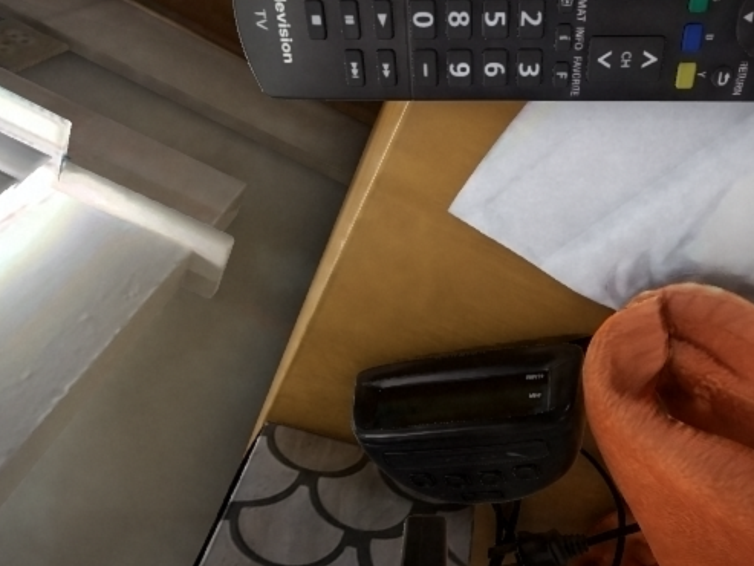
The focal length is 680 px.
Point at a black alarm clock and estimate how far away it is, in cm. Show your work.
Location: (429, 404)
Opposite edges: (463, 353), (480, 504)
Apparent size = sqrt((480 - 463)^2 + (504 - 353)^2) = 152 px
Actual size ≈ 6.7 cm
Depth = focal length * actual size / apparent size = 680 * 6.7 / 152 = 30.0 cm
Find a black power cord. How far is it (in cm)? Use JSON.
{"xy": [563, 548], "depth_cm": 33.4}
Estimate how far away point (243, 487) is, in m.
0.30
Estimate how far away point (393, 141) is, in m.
0.25
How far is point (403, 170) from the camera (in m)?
0.25
